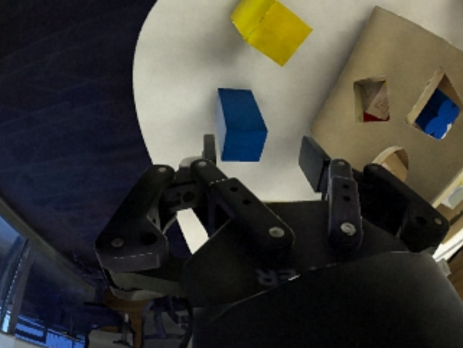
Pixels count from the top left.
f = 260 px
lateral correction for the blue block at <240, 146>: left
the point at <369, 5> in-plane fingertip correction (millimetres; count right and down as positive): +102, -109
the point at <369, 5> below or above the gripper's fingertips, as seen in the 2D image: above
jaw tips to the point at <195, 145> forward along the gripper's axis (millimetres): 76
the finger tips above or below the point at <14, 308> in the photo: above
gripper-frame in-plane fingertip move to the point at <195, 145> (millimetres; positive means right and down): -45, +35
